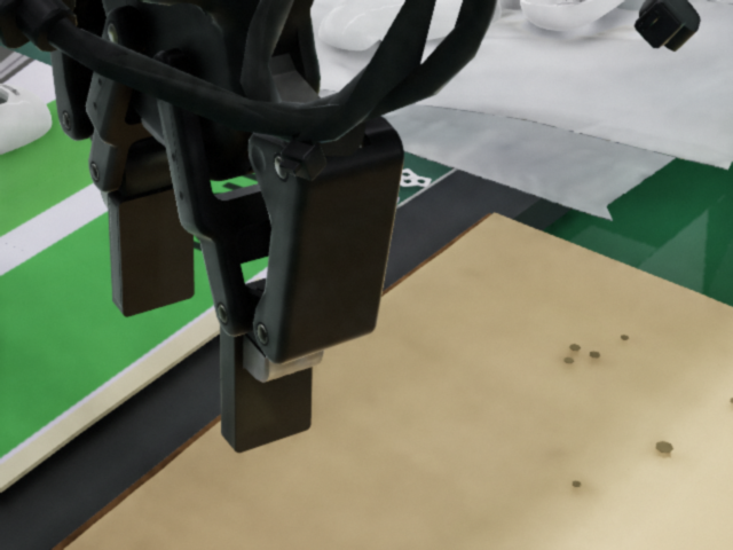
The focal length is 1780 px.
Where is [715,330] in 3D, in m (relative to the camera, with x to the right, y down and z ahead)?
(0.123, 0.020, 0.626)

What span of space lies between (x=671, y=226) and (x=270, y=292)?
14.27 inches

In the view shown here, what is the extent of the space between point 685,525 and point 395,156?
0.685 ft

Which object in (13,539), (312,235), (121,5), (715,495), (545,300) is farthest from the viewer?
(545,300)

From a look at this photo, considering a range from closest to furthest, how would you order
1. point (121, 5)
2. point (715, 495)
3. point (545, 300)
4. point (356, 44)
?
1. point (121, 5)
2. point (715, 495)
3. point (545, 300)
4. point (356, 44)

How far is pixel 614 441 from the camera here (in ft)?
1.866

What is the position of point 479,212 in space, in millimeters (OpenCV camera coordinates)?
(44, -24, 690)

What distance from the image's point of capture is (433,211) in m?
0.688

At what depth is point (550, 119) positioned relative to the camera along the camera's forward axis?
2.391 feet

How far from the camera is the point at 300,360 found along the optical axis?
1.395ft

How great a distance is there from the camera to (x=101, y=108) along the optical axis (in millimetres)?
444

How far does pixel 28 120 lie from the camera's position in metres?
0.702

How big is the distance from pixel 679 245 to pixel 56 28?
46.5 centimetres

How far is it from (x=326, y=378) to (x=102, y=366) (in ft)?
0.241

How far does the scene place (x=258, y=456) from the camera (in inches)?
21.59

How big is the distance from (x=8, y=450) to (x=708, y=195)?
34.0 centimetres

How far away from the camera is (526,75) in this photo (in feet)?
2.498

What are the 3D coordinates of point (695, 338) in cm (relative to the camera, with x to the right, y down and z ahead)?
(11.5, 2.2, 62.1)

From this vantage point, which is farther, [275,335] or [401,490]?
[401,490]

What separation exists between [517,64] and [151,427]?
0.923ft

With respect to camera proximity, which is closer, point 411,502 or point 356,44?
point 411,502

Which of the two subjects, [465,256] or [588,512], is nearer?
[588,512]

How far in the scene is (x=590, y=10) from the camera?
0.799 meters
